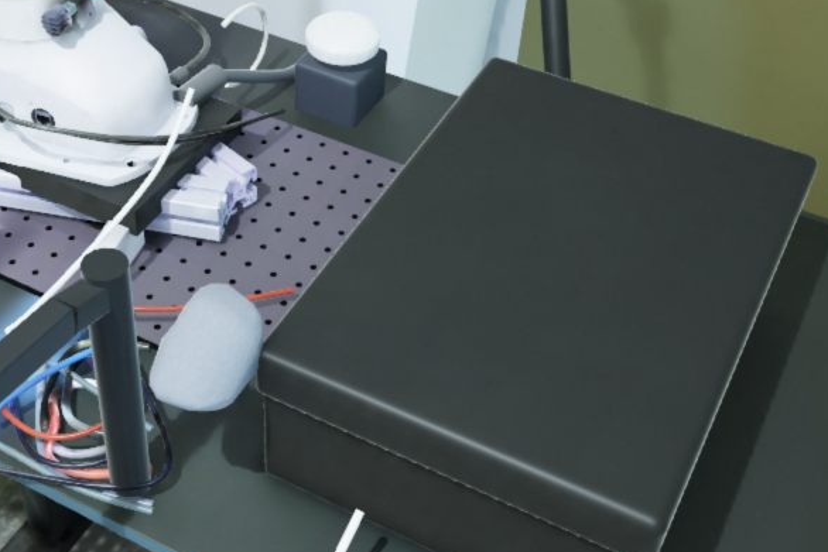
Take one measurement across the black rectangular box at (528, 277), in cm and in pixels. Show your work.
Real span ≈ 28.3 cm
Edges: (367, 210), (737, 364)
Span in pixels = √((737 − 367)² + (364 − 210)²) = 401 px
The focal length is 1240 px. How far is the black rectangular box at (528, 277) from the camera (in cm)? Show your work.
Depth = focal length × real span / span in pixels = 1240 × 28.3 / 401 = 87.5 cm
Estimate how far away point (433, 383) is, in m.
0.81
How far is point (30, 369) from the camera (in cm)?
71.9
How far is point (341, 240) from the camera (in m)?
1.10
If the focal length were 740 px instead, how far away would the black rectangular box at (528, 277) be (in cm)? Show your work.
Depth = focal length × real span / span in pixels = 740 × 28.3 / 401 = 52.2 cm
